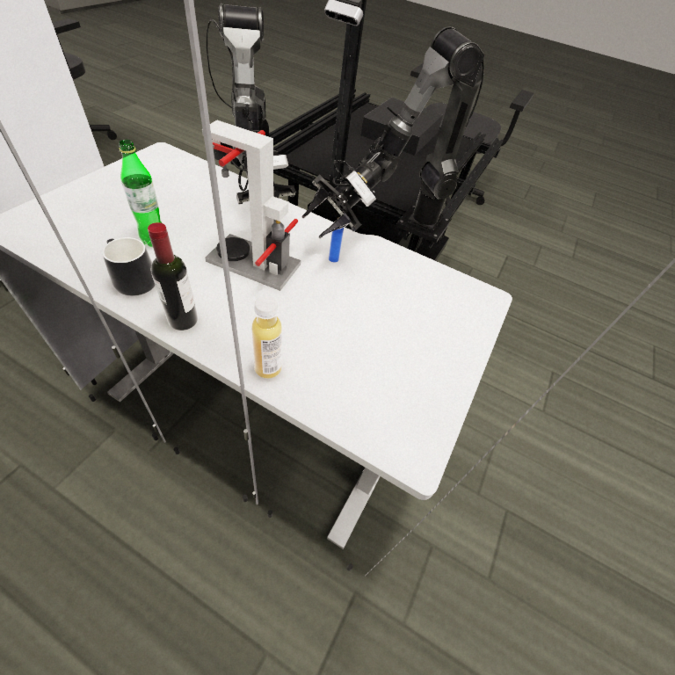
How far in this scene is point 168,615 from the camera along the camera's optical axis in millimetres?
1128

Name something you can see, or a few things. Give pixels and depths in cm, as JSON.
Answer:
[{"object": "dark wine bottle", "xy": [181, 292], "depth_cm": 75.2}, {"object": "grey machine", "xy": [276, 270], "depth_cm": 93.9}, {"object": "orange juice bottle", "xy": [271, 363], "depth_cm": 74.1}, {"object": "black mug", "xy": [129, 258], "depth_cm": 89.8}, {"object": "green bottle", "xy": [144, 196], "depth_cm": 87.7}]

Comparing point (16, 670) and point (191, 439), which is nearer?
point (16, 670)

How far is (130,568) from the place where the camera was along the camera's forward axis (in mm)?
1188

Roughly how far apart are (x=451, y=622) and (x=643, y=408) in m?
1.32

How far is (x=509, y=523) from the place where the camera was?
1403 mm

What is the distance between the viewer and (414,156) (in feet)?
4.82

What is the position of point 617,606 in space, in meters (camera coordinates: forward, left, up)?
(1.279, -0.901, -0.864)

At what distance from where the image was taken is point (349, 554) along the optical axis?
4.205 feet

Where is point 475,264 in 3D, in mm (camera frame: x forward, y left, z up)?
(2313, -806, 422)

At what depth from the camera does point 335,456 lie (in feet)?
4.86

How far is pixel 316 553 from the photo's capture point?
127.2cm

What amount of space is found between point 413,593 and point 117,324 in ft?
4.60

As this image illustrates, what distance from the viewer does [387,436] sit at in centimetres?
73.6

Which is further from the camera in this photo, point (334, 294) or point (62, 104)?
point (62, 104)

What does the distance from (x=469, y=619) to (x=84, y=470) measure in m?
1.33

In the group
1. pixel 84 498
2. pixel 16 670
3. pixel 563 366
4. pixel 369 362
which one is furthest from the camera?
pixel 563 366

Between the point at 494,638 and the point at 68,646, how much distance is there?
3.925 ft
